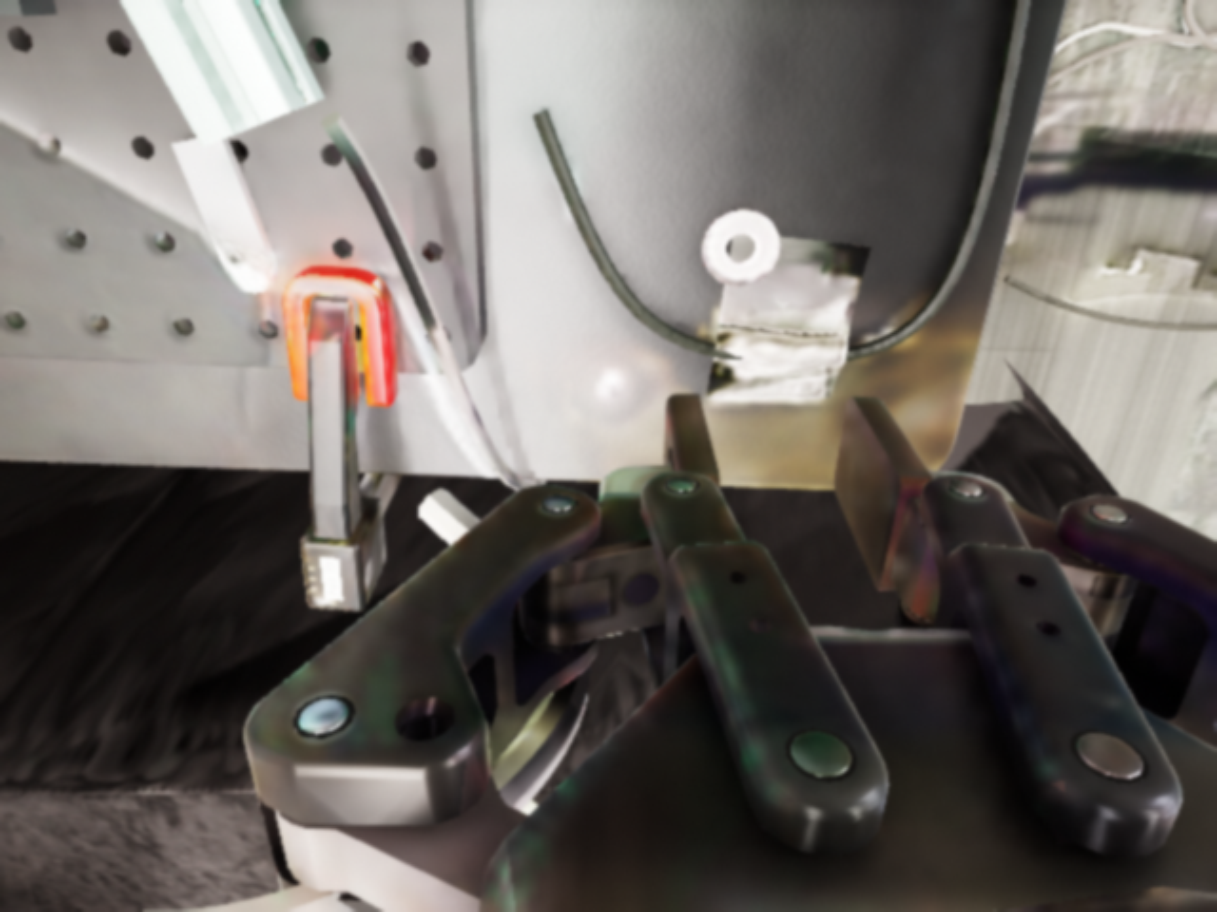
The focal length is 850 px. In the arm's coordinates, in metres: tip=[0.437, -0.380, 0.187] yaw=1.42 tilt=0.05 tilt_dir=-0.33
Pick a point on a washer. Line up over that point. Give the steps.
Washer: pixel (715, 261)
Where the gripper would land: (725, 290)
Gap right in the picture ≈ -0.003 m
Gap up in the picture ≈ 0.010 m
Picture right, in the arm's axes = (cos(yaw), sin(yaw)) = (cos(1.42), sin(1.42)) = (0.150, 0.989)
Picture up, in the arm's axes = (-sin(yaw), cos(yaw)) = (-0.989, 0.150)
Move = gap right × picture right + gap up × picture up = -0.003 × (0.150, 0.989) + 0.010 × (-0.989, 0.150) = (-0.010, -0.001) m
Goal = tip + move = (0.437, -0.380) + (-0.010, -0.001) = (0.427, -0.381) m
Length of the move = √((-0.010)² + (-0.001)²) = 0.010 m
Already lined up (within 0.02 m)? 0.010 < 0.02, so yes
